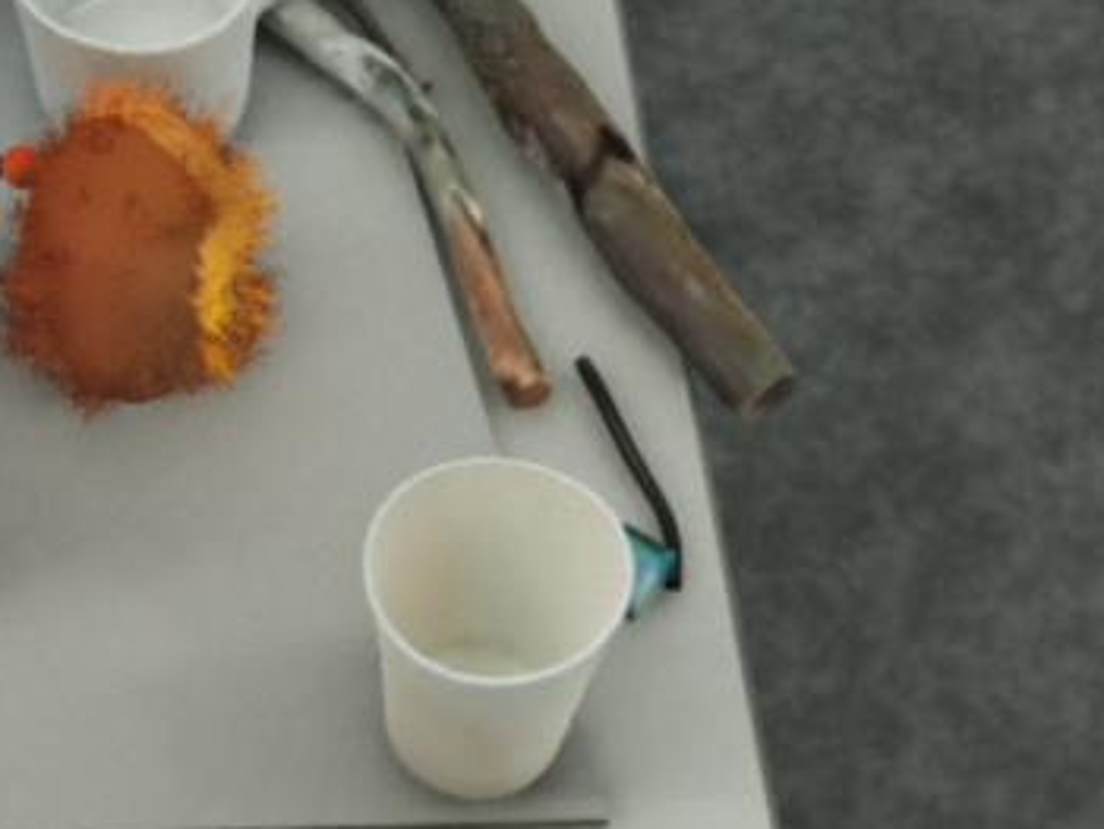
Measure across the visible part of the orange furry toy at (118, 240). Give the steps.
Physical size ≈ 10.4 cm
Edge pixels: (87, 88), (152, 399)
Size in pixels = √((152 − 87)² + (399 − 88)²) = 318 px
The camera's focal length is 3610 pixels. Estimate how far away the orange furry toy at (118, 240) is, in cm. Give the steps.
Distance = focal length × physical size / size in pixels = 3610 × 10.4 / 318 = 118.1 cm
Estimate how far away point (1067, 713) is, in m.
1.972
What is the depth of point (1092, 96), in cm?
217.6
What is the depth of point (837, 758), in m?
1.966
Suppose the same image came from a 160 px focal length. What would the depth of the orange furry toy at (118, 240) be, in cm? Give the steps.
Distance = focal length × physical size / size in pixels = 160 × 10.4 / 318 = 5.2 cm
